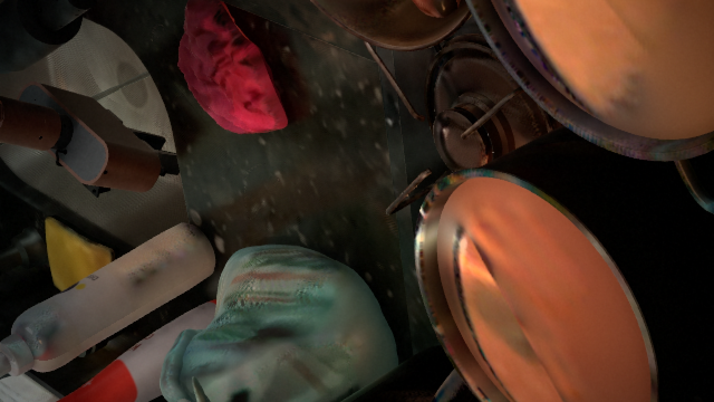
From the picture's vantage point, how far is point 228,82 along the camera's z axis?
1.616 meters

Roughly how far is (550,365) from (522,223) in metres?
0.099

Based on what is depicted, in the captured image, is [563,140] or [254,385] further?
[254,385]

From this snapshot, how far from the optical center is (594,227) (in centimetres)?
104.9

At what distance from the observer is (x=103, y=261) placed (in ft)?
6.612

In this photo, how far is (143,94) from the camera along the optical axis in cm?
214.3

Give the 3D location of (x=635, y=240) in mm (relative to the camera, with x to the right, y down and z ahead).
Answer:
(158, 23, 1054)

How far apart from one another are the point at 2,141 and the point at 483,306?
74.3cm

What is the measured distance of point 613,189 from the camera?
107.2 centimetres

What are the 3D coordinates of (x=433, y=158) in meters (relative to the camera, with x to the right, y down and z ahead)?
(0.059, -0.033, 1.439)

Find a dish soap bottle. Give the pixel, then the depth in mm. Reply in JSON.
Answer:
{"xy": [162, 264], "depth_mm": 1796}

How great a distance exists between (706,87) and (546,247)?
0.564ft

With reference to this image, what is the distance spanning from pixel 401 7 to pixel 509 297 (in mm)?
223

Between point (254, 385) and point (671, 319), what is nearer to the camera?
point (671, 319)

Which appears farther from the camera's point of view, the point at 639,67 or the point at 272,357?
the point at 272,357

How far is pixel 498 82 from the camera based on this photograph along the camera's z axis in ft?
4.318

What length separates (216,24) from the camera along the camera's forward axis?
1.601 m

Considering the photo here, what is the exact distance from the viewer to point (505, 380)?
3.898 feet
